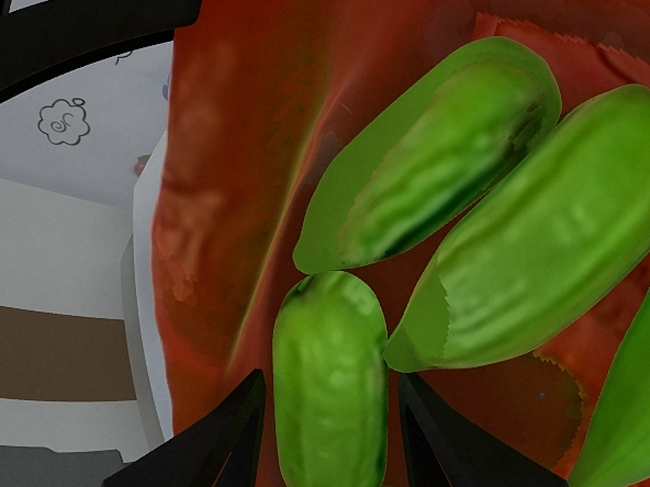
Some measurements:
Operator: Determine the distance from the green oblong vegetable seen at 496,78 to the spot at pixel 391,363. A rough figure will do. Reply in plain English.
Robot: ~4 inches
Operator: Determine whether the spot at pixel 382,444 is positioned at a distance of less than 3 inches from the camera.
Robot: No
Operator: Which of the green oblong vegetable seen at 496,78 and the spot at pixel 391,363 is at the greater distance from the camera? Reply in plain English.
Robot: The spot at pixel 391,363, I'd say.
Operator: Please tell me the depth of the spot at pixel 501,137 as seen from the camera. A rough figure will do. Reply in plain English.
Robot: Estimated at 3 inches.
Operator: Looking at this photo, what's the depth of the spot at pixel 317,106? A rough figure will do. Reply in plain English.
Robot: Maybe 3 inches.
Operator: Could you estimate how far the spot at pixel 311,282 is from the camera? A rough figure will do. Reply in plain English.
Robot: Estimated at 4 inches.
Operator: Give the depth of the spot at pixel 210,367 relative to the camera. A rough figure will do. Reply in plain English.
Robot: 3 inches.
